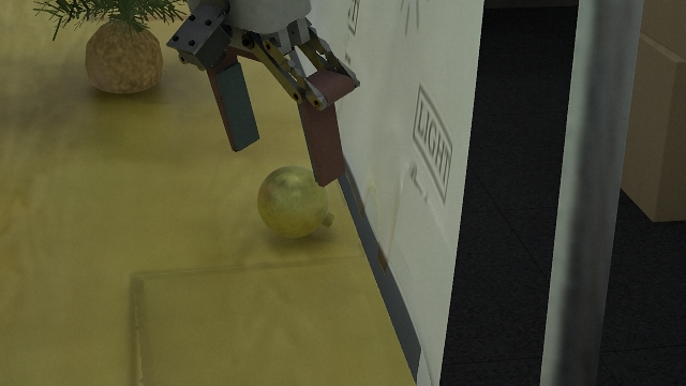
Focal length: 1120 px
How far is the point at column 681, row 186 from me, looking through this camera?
2.47 m.

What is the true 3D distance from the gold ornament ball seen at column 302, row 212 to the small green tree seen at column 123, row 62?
0.34 m.

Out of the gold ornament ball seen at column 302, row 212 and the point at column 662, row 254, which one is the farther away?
The point at column 662, row 254.

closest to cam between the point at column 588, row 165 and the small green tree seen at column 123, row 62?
The point at column 588, row 165.

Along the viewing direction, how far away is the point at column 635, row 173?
2.58 m.

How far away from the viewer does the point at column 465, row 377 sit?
1.93 m.

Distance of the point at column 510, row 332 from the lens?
2.07 m.

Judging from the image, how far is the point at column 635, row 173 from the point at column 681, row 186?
0.13 m.

